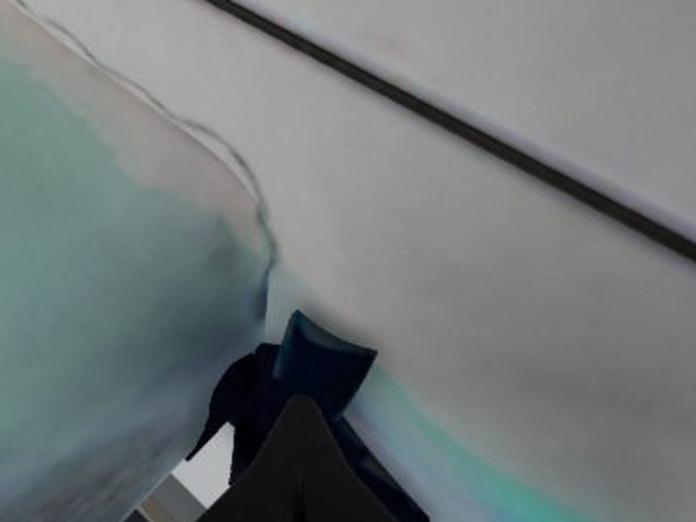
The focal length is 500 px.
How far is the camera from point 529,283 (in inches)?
3.13

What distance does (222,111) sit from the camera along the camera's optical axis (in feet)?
0.32

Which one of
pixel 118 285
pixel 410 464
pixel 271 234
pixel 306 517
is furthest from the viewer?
pixel 410 464

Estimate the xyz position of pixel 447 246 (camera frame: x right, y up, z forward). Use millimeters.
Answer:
(16, 2, 85)

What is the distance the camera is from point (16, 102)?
10.3 centimetres

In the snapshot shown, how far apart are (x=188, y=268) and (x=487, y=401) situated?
0.217ft

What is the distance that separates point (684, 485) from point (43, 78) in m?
0.15

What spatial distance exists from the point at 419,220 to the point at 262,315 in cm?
6.8

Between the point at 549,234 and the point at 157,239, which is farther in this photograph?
the point at 157,239

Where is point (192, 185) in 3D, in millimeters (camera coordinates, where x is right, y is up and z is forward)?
(-33, 16, 102)

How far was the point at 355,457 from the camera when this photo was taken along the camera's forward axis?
15.1 centimetres

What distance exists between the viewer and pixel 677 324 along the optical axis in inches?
2.75

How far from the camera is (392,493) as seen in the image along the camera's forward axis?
151 mm

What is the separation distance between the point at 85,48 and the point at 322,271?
0.259 ft

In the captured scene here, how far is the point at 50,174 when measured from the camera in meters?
0.10

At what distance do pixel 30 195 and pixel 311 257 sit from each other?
5.9 cm

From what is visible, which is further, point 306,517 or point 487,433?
point 487,433

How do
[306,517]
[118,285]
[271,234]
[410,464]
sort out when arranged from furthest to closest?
[410,464], [271,234], [118,285], [306,517]

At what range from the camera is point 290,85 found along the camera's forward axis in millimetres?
83

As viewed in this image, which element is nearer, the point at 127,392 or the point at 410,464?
the point at 127,392

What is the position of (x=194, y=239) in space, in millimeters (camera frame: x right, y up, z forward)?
(-32, 4, 100)

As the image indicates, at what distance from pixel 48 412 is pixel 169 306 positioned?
28 mm

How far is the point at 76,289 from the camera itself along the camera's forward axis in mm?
86
